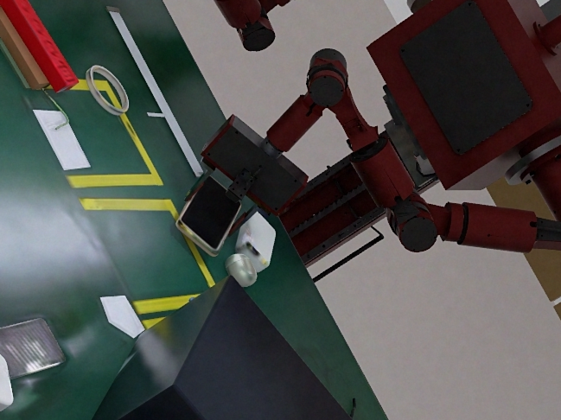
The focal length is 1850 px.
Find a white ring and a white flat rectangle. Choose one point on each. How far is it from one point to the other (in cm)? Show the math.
White ring: at (99, 69), depth ≈ 303.1 cm
White flat rectangle: at (72, 148), depth ≈ 283.1 cm
Offset in the image plane ≈ 14.1 cm
Depth offset = 303.1 - 283.1 = 20.0 cm
Distance = √(offset in the image plane² + depth offset²) = √(14.1² + 20.0²) = 24.5 cm
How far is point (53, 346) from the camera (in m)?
2.488
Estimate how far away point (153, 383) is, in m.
2.416
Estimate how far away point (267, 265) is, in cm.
310.5
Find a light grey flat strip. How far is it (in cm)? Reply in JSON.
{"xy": [134, 49], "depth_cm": 318.8}
